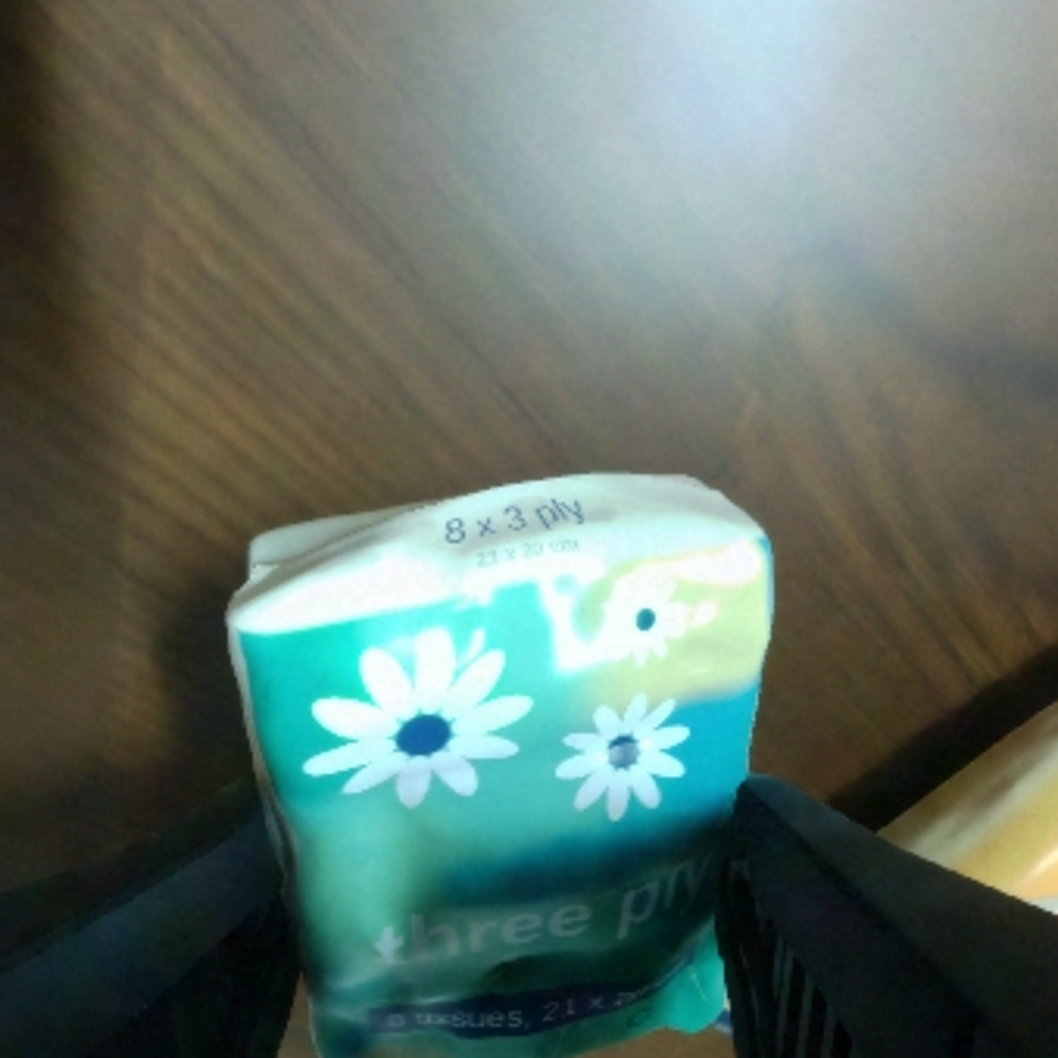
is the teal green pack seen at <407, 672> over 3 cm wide yes
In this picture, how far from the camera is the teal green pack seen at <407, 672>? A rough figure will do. around 6 cm
